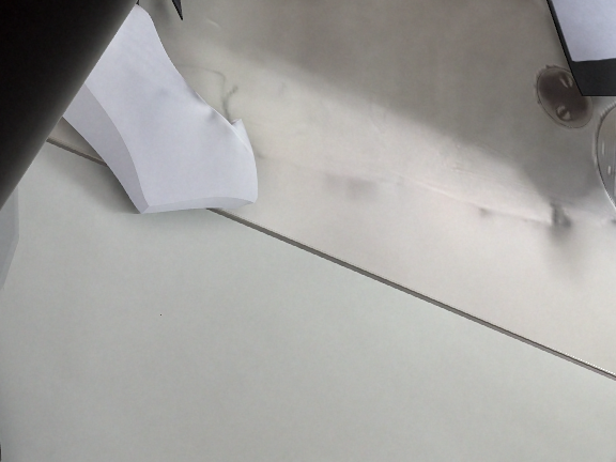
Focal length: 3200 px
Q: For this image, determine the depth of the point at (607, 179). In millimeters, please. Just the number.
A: 1125
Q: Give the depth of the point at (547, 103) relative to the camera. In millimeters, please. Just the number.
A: 1127
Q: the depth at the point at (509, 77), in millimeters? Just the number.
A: 1123
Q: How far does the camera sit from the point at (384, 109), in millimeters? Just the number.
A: 1084
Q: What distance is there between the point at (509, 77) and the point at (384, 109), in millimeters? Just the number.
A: 61
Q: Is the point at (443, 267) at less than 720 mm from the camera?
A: no
